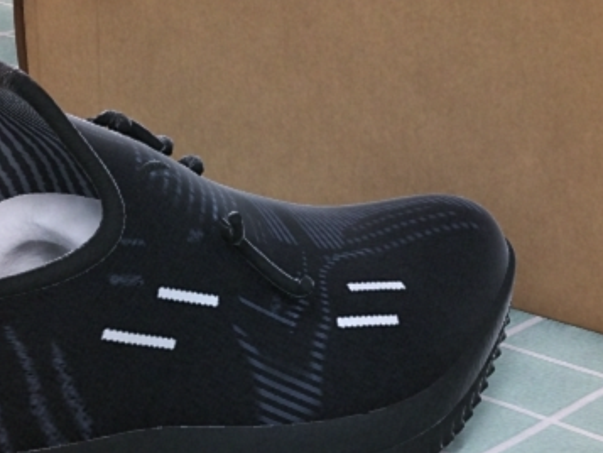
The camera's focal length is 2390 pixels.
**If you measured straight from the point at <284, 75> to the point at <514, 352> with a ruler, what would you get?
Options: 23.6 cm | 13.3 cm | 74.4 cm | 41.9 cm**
13.3 cm

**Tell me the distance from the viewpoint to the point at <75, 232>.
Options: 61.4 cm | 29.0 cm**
61.4 cm

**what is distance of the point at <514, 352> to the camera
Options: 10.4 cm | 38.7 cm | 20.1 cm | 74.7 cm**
74.7 cm

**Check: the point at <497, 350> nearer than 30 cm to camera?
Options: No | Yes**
No

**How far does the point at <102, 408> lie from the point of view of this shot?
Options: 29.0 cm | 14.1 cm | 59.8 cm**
59.8 cm

